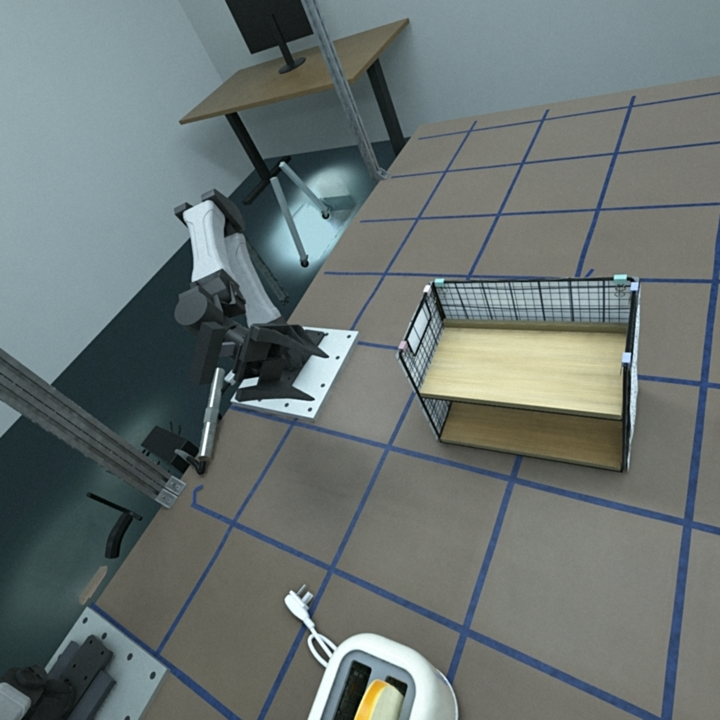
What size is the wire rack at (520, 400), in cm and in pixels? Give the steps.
Physical size ≈ 33.9 cm
Edge pixels: (401, 367), (636, 374)
Size in pixels = √((636 - 401)² + (374 - 367)²) = 235 px
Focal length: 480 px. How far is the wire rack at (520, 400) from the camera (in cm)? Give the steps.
Distance from the camera = focal length · physical size / size in pixels = 480 · 33.9 / 235 = 69.2 cm
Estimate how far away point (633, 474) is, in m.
0.72
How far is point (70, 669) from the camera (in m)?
0.83
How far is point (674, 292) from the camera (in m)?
0.90
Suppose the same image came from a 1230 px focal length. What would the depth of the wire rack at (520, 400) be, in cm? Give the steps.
Distance from the camera = focal length · physical size / size in pixels = 1230 · 33.9 / 235 = 177.4 cm
